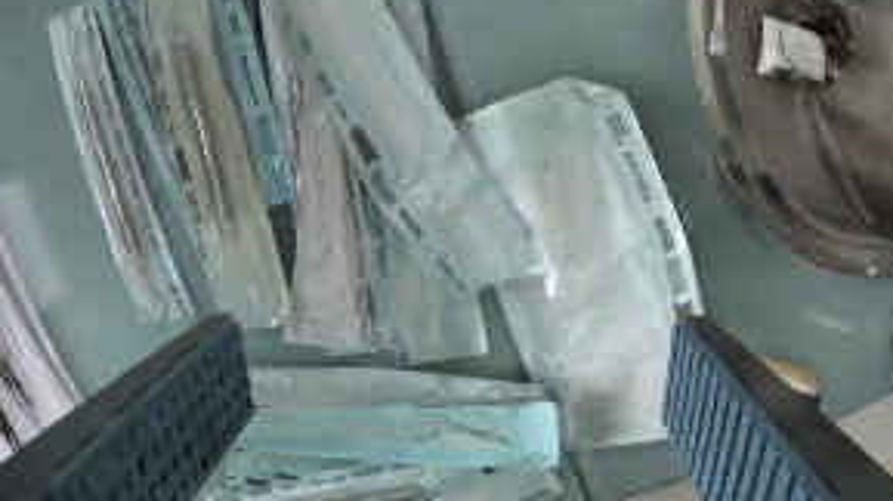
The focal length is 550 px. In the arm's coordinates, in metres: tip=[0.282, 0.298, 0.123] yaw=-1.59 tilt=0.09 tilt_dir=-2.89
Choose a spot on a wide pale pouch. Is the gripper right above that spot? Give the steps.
Wide pale pouch: at (625, 224)
Where the gripper would land: (469, 198)
Gap right in the image ~ 0.072 m
Gap up in the image ~ -0.011 m
Image right, in the arm's axes = (cos(yaw), sin(yaw)) = (cos(-1.59), sin(-1.59)) = (-0.019, -1.000)
Image up, in the arm's axes = (-sin(yaw), cos(yaw)) = (1.000, -0.019)
Move = gap right * image right + gap up * image up = 0.072 * (-0.019, -1.000) + (-0.011) * (1.000, -0.019) = (-0.012, -0.072) m
New position = tip + move = (0.282, 0.298) + (-0.012, -0.072) = (0.270, 0.226) m
Length of the move = sqrt((-0.012)**2 + (-0.072)**2) = 0.073 m
Lined up (within 0.02 m)? 0.073 >= 0.02, so no
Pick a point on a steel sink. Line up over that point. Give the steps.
Steel sink: at (860, 187)
Where the gripper would land: (469, 198)
Gap right in the image ~ 0.280 m
Gap up in the image ~ -0.007 m (measured in the arm's xy plane; from this camera angle, the point appears above the landing spot)
Image right, in the arm's axes = (cos(yaw), sin(yaw)) = (cos(-1.59), sin(-1.59)) = (-0.019, -1.000)
Image up, in the arm's axes = (-sin(yaw), cos(yaw)) = (1.000, -0.019)
Move = gap right * image right + gap up * image up = 0.280 * (-0.019, -1.000) + (-0.007) * (1.000, -0.019) = (-0.012, -0.280) m
New position = tip + move = (0.282, 0.298) + (-0.012, -0.280) = (0.270, 0.018) m
Length of the move = sqrt((-0.012)**2 + (-0.280)**2) = 0.280 m
Already lined up (within 0.02 m)? 0.280 >= 0.02, so no
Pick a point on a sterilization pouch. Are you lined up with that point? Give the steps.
Sterilization pouch: at (103, 149)
Where the gripper would land: (469, 198)
Gap right in the image ~ -0.201 m
Gap up in the image ~ 0.033 m
Image right, in the arm's axes = (cos(yaw), sin(yaw)) = (cos(-1.59), sin(-1.59)) = (-0.019, -1.000)
Image up, in the arm's axes = (-sin(yaw), cos(yaw)) = (1.000, -0.019)
Move = gap right * image right + gap up * image up = -0.201 * (-0.019, -1.000) + 0.033 * (1.000, -0.019) = (0.037, 0.200) m
New position = tip + move = (0.282, 0.298) + (0.037, 0.200) = (0.319, 0.498) m
Length of the move = sqrt(0.037**2 + 0.200**2) = 0.203 m
Lined up (within 0.02 m)? 0.203 >= 0.02, so no
